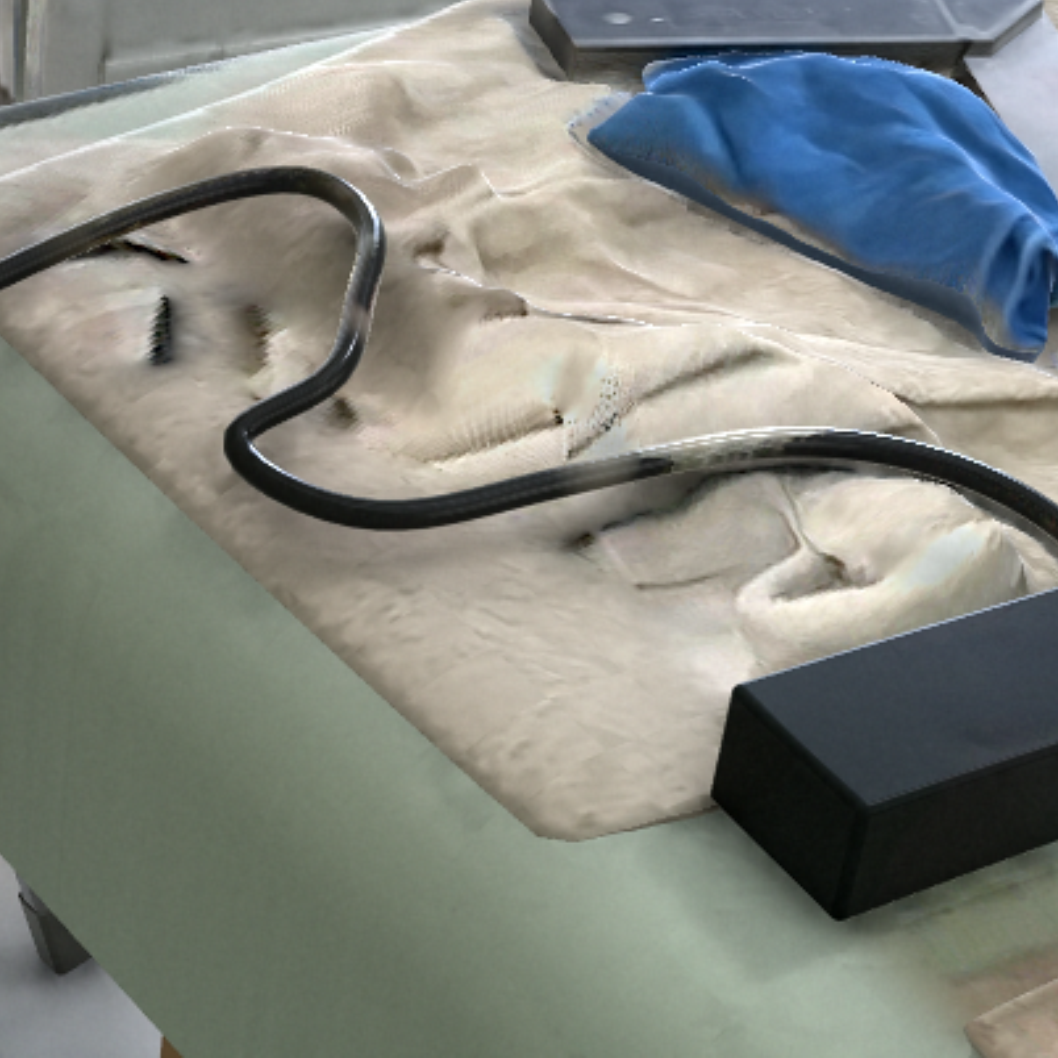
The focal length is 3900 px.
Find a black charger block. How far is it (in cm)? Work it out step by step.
Pixel: (985, 709)
Endpoints: (929, 626), (1013, 857)
Span in the image = √((1013 - 929)² + (857 - 626)²) = 246 px
Actual span ≈ 6.2 cm
Depth = focal length · actual span / span in the image = 3900 · 6.2 / 246 = 98.3 cm
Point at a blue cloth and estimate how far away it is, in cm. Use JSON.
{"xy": [930, 201], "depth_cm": 117.2}
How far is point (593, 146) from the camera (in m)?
1.21
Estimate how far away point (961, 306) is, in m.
1.15
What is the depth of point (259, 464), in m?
1.02
